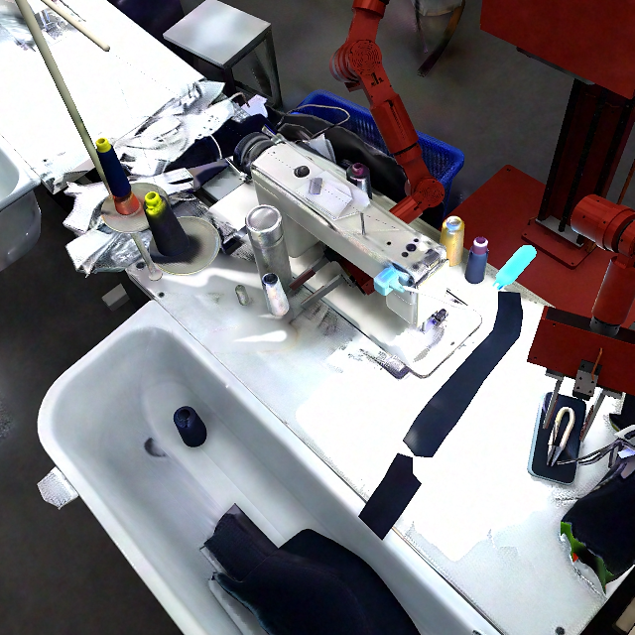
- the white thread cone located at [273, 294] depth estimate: 123 centimeters.
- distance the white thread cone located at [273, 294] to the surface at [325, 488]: 35 centimeters.
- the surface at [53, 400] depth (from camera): 127 centimeters.
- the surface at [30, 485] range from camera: 188 centimeters.
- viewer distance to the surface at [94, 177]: 243 centimeters.
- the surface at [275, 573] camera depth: 120 centimeters.
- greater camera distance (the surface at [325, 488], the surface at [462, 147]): The surface at [462, 147].
